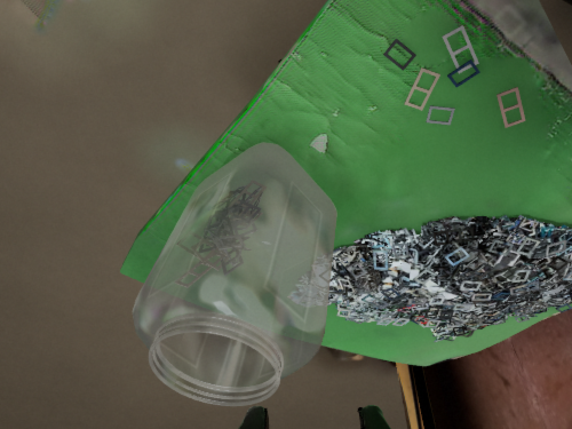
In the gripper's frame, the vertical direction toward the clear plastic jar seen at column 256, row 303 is down.
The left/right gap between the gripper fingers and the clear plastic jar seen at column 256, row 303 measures 3.5 centimeters to the left.
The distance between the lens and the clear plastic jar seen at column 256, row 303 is 25.9 centimeters.
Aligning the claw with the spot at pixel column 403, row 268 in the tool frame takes 8.7 centimeters to the right and 12.1 centimeters down.
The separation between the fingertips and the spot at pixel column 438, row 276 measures 34.3 centimeters.
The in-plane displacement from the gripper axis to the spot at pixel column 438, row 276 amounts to 12.2 centimeters to the right and 12.6 centimeters down.
